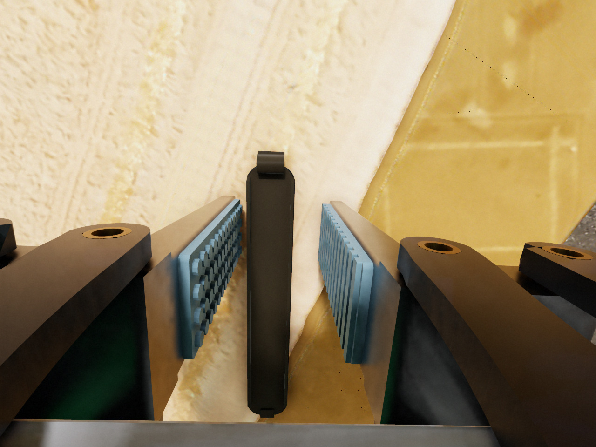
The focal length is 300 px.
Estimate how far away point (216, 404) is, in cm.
13.8
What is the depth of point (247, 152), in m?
0.110
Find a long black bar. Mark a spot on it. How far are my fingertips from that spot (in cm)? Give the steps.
Where the fingertips would meet: pixel (281, 231), depth ≈ 11.2 cm
Long black bar: pixel (266, 295), depth ≈ 12.2 cm
Ahead = object depth - fingertip depth = 12.2 - 11.2 = 1.0 cm
Right of the fingertips ≈ -0.7 cm
Down from the fingertips ≈ 2.6 cm
Distance = √(ahead² + right² + down²) = √(1.0² + (-0.7)² + 2.6²) = 2.9 cm
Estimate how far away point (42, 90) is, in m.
0.103
